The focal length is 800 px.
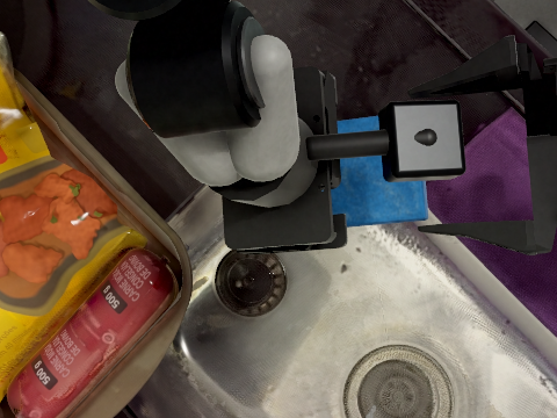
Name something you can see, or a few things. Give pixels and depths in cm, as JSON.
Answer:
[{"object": "black sink strainer plug", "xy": [258, 273], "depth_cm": 89.7}]

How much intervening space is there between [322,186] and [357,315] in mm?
454

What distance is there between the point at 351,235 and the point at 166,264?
0.861 ft

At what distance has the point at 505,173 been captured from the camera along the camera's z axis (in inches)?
27.75

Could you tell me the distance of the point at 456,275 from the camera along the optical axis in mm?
877

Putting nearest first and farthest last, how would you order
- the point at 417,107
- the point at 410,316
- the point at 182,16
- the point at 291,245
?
the point at 182,16, the point at 417,107, the point at 291,245, the point at 410,316

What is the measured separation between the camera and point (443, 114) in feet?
1.418

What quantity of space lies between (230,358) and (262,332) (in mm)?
47

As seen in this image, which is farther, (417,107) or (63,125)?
(63,125)

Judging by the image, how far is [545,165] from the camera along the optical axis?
19.15 inches

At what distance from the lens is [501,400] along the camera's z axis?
0.866 metres

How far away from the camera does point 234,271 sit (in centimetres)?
90.1

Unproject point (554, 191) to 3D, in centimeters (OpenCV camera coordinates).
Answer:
(16.7, -1.1, 48.6)

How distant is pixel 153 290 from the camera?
69.0 centimetres

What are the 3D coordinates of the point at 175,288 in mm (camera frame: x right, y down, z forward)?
(-91, 70, 711)

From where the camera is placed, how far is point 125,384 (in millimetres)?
686

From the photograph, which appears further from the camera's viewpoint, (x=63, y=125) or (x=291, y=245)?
(x=63, y=125)

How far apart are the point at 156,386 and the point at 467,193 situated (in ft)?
1.272
